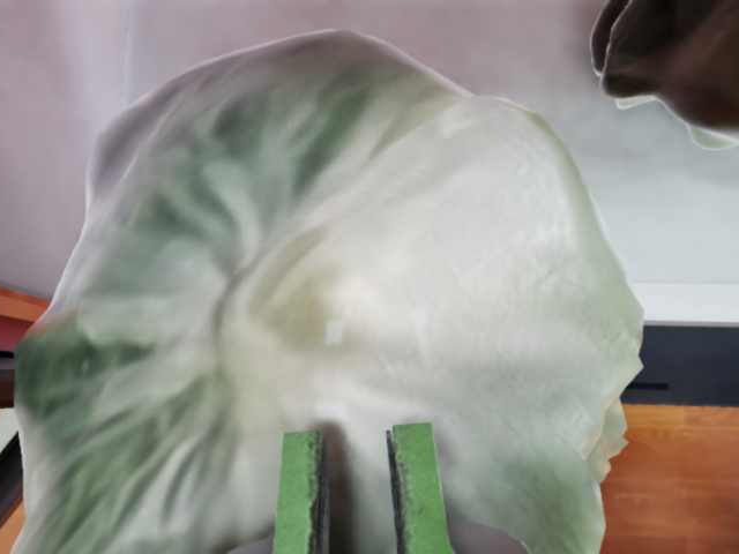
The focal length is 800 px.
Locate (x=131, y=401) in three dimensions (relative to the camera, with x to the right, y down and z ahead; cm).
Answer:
(-6.0, 3.1, 19.7)

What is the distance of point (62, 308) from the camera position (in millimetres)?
235

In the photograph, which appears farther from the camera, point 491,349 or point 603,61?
point 603,61

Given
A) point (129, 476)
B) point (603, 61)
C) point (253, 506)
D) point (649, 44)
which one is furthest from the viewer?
point (603, 61)

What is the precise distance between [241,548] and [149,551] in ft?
0.16

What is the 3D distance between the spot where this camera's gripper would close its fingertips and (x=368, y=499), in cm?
1.1

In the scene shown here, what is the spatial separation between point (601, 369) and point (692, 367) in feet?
1.00

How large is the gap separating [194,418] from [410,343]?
0.174 feet

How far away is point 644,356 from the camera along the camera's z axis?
472mm

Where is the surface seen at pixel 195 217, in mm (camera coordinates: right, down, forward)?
(-46, -16, 211)

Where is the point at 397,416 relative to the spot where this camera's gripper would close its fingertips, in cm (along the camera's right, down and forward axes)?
(0.8, -0.9, 1.5)

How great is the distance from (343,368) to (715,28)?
0.26 meters

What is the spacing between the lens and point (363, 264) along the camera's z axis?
0.571ft

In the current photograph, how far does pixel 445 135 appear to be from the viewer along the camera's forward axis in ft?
0.65

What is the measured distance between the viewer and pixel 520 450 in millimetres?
173

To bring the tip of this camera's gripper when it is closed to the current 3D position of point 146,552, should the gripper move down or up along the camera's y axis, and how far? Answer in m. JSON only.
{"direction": "down", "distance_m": 0.019}

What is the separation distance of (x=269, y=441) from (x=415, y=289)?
0.05m

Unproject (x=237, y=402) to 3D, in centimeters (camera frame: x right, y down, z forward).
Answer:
(-3.0, 2.8, 17.7)

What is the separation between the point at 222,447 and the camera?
174mm

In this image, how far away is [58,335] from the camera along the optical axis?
23.0 cm

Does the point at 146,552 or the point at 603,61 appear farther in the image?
the point at 603,61

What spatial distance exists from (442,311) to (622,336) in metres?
0.05

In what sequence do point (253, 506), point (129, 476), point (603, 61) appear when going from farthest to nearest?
point (603, 61) > point (129, 476) > point (253, 506)

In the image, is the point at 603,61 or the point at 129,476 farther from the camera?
the point at 603,61

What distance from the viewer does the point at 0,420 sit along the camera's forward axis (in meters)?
0.43

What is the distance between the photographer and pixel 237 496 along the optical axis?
0.545 feet

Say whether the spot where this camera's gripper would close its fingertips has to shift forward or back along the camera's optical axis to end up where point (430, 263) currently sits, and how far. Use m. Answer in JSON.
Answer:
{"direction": "forward", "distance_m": 0.021}
